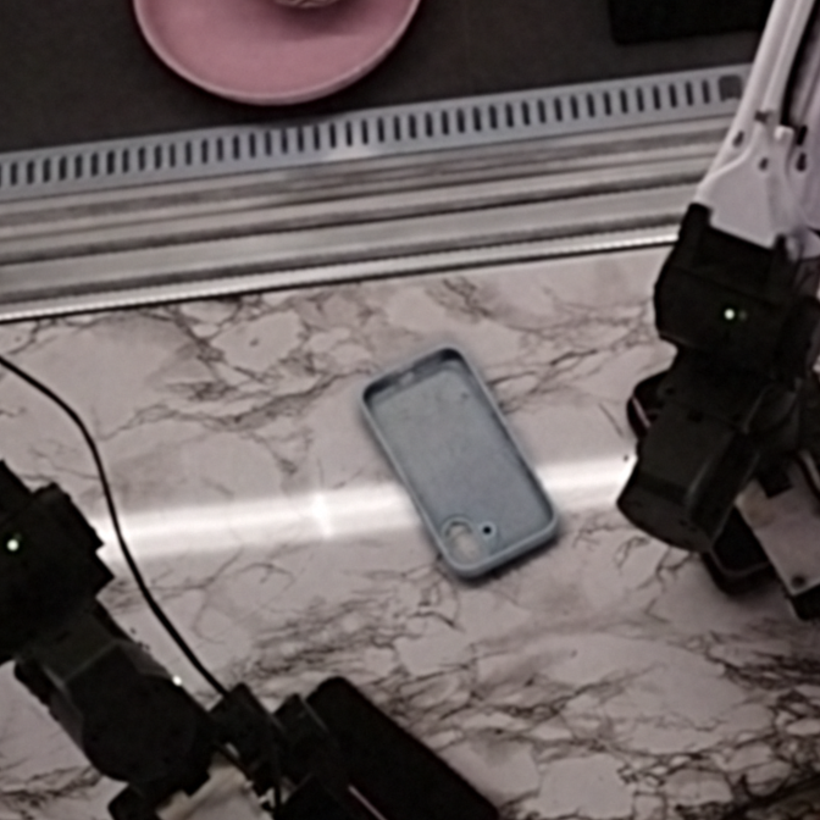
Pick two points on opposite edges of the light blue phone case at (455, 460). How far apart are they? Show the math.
True size: about 7.6 cm
Endpoints: (405, 489), (511, 430)
Size in pixels = sqrt((511 - 405)^2 + (489 - 430)^2) = 121 px
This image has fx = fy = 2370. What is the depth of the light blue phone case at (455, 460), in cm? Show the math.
Distance = focal length * true size / size in pixels = 2370 * 7.6 / 121 = 148.9 cm
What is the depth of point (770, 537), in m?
1.329
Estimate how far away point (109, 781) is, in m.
1.437
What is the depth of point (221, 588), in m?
1.475
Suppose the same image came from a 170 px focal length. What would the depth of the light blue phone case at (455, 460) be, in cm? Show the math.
Distance = focal length * true size / size in pixels = 170 * 7.6 / 121 = 10.7 cm
